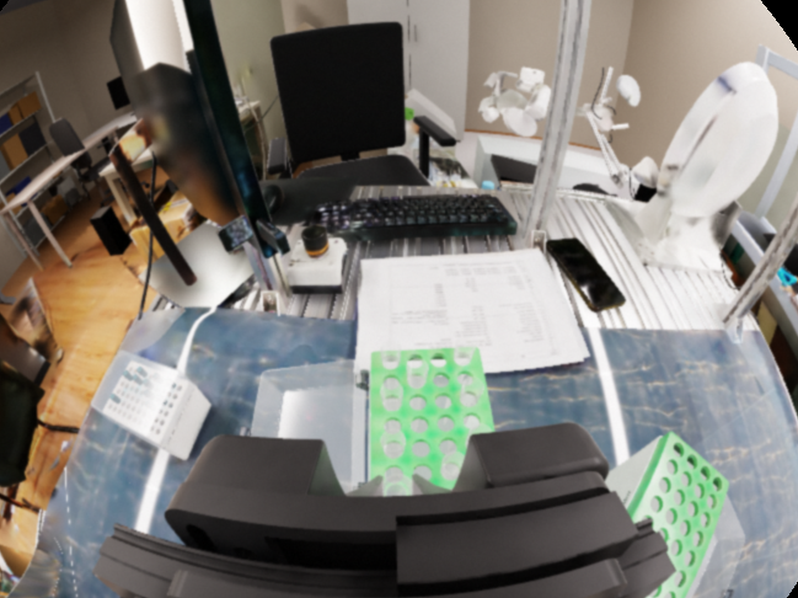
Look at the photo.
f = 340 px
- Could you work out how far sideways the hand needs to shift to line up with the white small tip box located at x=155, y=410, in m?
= 0.240 to the left
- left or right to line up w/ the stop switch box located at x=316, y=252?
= left
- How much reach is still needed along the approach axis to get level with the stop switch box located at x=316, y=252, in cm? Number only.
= 33.9
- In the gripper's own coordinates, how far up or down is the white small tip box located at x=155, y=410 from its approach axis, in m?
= 0.069 down
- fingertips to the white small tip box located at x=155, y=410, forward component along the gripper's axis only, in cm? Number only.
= 11.7
